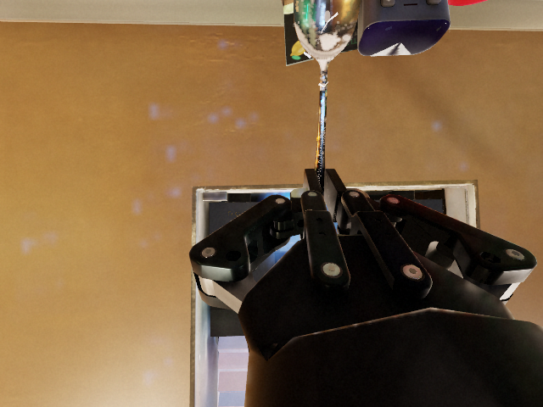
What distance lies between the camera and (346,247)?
0.093 metres

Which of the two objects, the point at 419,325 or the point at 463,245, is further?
the point at 463,245

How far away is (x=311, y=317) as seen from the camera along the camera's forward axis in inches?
2.63

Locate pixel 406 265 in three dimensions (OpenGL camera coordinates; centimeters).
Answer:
(4.3, -2.0, -7.4)

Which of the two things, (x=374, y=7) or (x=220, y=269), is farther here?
(x=374, y=7)

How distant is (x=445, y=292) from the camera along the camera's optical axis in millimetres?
73

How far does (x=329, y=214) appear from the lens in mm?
100

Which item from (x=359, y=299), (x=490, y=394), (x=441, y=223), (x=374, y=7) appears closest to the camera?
(x=490, y=394)

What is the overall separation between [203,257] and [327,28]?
171 mm

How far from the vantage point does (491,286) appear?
83 millimetres

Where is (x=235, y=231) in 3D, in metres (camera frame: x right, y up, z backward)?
(-0.015, -0.012, -0.099)

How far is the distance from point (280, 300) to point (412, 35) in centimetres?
17.2

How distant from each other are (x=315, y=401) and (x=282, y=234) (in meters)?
0.091

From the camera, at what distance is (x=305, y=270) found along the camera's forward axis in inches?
3.24

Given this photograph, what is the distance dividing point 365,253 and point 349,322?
1.23 inches

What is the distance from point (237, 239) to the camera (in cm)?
9.4

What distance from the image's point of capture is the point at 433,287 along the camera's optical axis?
0.245 ft
